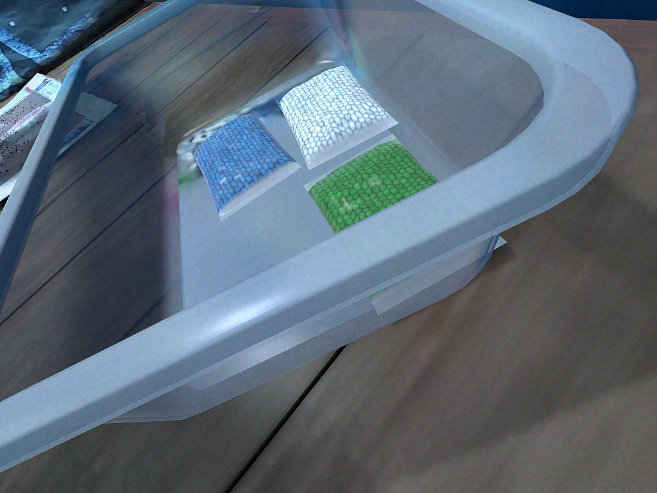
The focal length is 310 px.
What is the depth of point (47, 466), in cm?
11.6
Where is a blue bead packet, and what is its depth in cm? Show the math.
Location: (228, 168)
Edge pixels: (207, 183), (274, 137)
Size in the image = √((274 - 207)² + (183 - 137)²) = 81 px
True size ≈ 4.1 cm
Depth = focal length × true size / size in the image = 310 × 4.1 / 81 = 15.7 cm
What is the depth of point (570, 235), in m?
0.097
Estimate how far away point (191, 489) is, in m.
0.095
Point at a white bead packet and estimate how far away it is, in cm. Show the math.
Location: (340, 98)
Edge pixels: (293, 132), (368, 93)
Size in the image = √((368 - 293)² + (132 - 93)²) = 85 px
True size ≈ 4.1 cm
Depth = focal length × true size / size in the image = 310 × 4.1 / 85 = 15.0 cm
